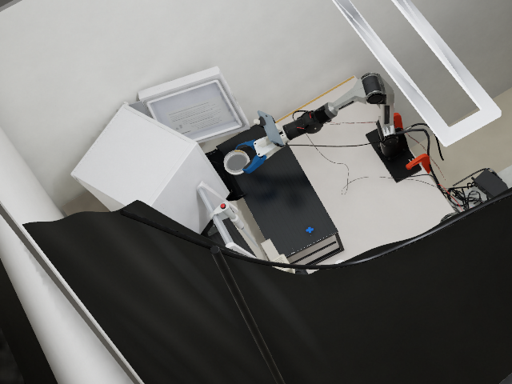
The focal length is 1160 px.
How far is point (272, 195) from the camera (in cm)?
416.9
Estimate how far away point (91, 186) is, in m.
3.877
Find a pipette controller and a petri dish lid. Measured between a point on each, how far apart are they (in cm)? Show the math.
Pipette controller: at (222, 210), depth ≈ 386.5 cm
Petri dish lid: at (230, 163), depth ≈ 413.9 cm
Offset across the image ≈ 16.2 cm
Depth offset = 413.9 − 386.5 = 27.4 cm
Total distance = √(offset across the image² + depth offset²) = √(16.2² + 27.4²) = 31.8 cm
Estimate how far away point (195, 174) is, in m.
3.908
